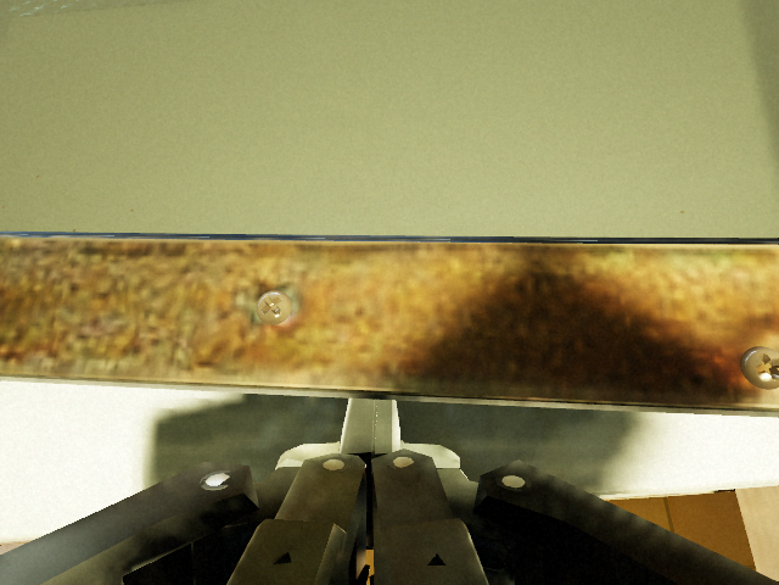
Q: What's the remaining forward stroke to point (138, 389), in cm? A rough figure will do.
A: 4 centimeters
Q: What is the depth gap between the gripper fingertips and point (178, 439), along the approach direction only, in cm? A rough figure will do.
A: 3 centimeters
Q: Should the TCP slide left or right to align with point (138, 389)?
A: Left
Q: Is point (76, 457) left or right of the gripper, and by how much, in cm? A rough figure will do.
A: 10 centimeters left
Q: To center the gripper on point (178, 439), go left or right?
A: Left
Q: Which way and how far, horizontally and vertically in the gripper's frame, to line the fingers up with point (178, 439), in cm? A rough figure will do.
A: 6 centimeters left / 2 centimeters down
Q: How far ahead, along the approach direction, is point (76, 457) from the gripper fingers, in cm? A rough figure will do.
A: 3 centimeters
